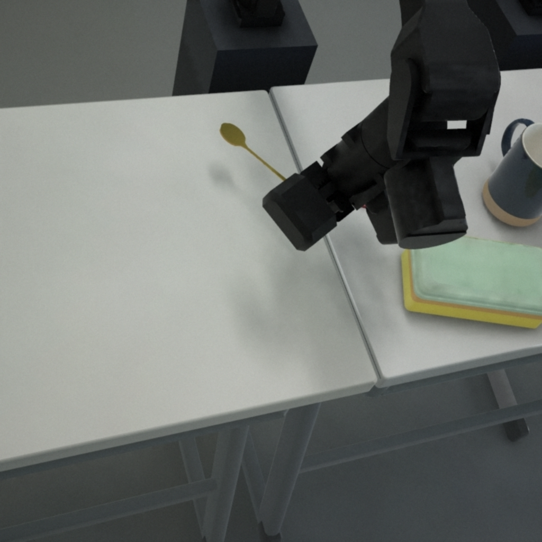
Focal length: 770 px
Relative to the camera, the spot at pixel <235, 24> is deeper than the spot at pixel <458, 215> by 421 mm.
The distance between the lens and the gold spoon at pixel <234, 137> is 835 mm.
Comparing the spot at pixel <331, 166> and the spot at pixel <467, 63>, the more distant object is the spot at pixel <331, 166>.
